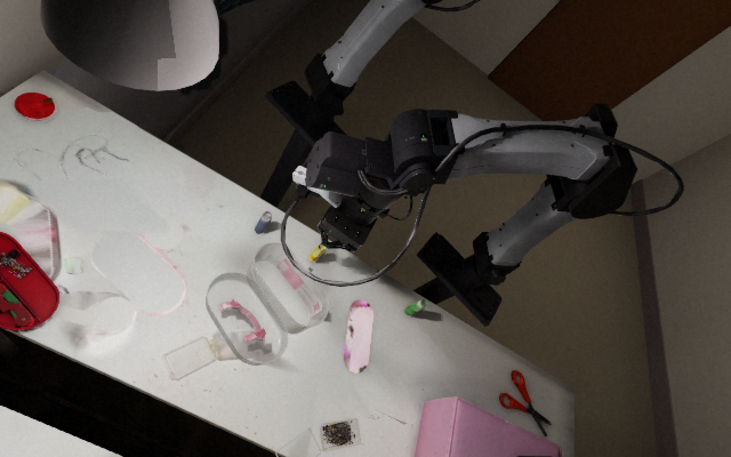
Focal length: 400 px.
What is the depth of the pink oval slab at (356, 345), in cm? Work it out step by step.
True span ≈ 13.1 cm
Edge pixels: (354, 373), (362, 299)
Apparent span = √((362 − 354)² + (373 − 299)²) = 74 px
Distance from the camera = focal length × true span ÷ apparent span = 400 × 13.1 ÷ 74 = 70.8 cm
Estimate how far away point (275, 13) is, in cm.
186.7
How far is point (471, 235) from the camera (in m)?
2.14
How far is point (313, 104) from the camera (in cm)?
79.5
